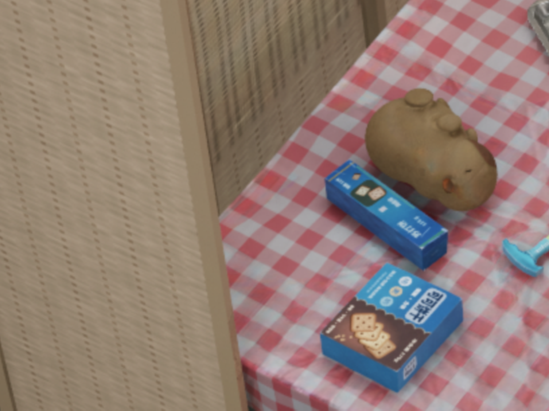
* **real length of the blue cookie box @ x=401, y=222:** 0.22 m
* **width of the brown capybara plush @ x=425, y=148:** 0.12 m
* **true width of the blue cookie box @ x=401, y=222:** 0.07 m
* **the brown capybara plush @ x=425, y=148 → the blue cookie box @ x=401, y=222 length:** 0.11 m
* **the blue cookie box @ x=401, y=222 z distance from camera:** 4.48 m
